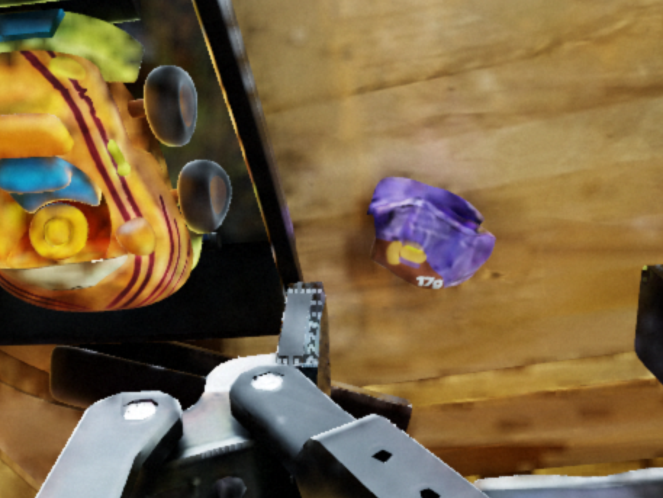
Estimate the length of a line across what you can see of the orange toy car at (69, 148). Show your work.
Physical size ~ 11.2 cm
Edge pixels: (20, 11), (128, 308)
Size in the image = sqrt((128 - 20)**2 + (308 - 11)**2) = 316 px
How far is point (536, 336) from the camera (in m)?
0.409
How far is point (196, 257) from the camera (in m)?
0.322
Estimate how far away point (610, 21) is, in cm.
28.0
